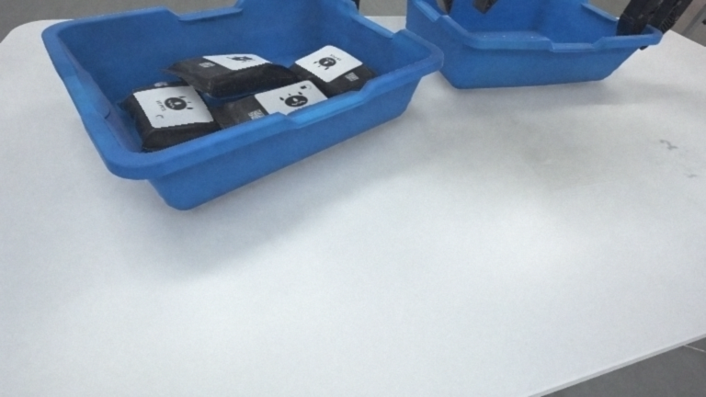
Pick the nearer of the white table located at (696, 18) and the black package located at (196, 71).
black package
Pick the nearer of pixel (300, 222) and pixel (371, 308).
pixel (371, 308)
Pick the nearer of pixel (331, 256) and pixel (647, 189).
pixel (331, 256)
